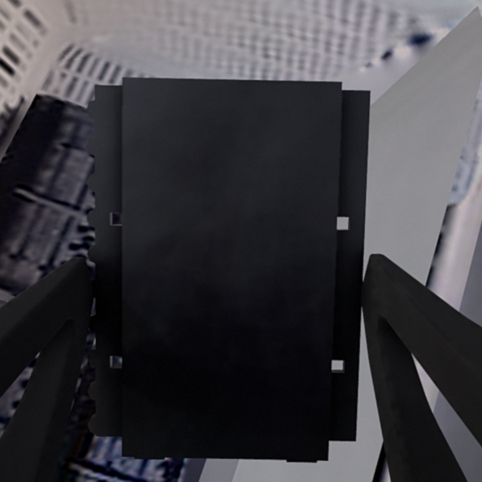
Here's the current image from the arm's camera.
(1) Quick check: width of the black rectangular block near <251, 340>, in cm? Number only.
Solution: 6.8
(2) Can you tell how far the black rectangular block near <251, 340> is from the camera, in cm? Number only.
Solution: 11.2
